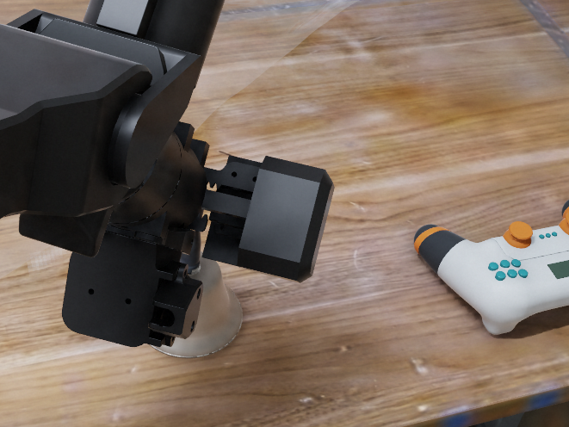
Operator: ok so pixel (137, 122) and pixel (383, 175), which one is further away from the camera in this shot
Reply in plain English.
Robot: That would be pixel (383, 175).
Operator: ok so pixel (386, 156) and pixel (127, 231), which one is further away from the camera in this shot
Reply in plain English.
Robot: That would be pixel (386, 156).
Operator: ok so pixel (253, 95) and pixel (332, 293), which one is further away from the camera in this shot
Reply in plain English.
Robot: That would be pixel (253, 95).
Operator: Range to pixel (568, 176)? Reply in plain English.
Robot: The camera is 835 mm from pixel (568, 176).
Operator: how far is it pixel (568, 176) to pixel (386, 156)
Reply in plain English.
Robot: It comes to 159 mm.
